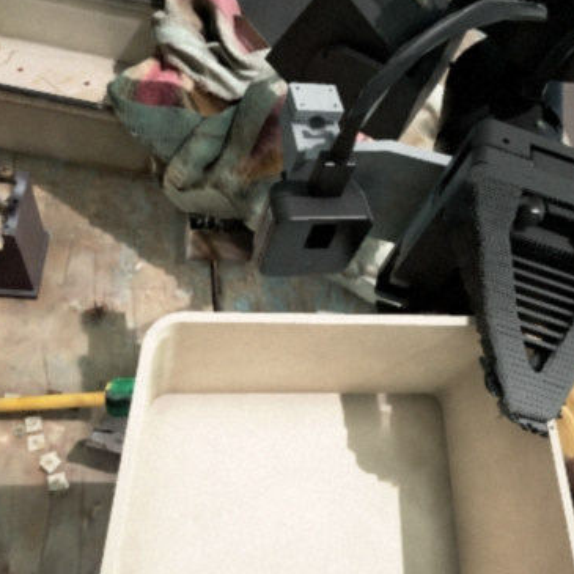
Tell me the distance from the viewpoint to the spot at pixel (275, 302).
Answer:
42.2 centimetres
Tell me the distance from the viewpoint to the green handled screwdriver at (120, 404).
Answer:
31.4 centimetres
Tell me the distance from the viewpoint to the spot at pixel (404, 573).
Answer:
19.0 centimetres
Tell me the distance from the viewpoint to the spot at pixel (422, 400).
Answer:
23.0 centimetres
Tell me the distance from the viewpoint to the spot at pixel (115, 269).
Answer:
40.8 centimetres
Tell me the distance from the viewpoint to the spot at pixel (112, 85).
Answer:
39.1 centimetres
